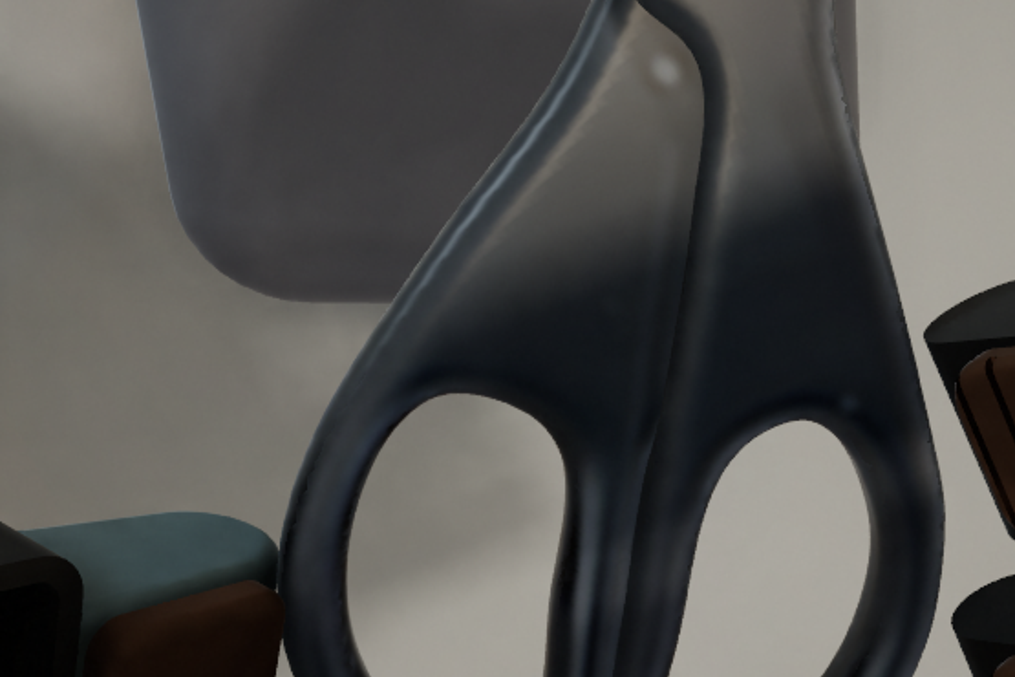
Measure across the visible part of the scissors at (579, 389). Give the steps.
True size ~ 4.9 cm
Opposite edges: (336, 389), (921, 389)
Size in the image = 921 - 336 = 585 px
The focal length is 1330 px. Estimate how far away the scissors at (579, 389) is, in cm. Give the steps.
Depth = focal length * true size / size in the image = 1330 * 4.9 / 585 = 11.1 cm
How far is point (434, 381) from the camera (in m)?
0.107
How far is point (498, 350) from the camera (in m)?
0.106
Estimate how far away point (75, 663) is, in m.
0.098
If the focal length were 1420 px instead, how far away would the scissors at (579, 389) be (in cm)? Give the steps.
Depth = focal length * true size / size in the image = 1420 * 4.9 / 585 = 11.9 cm
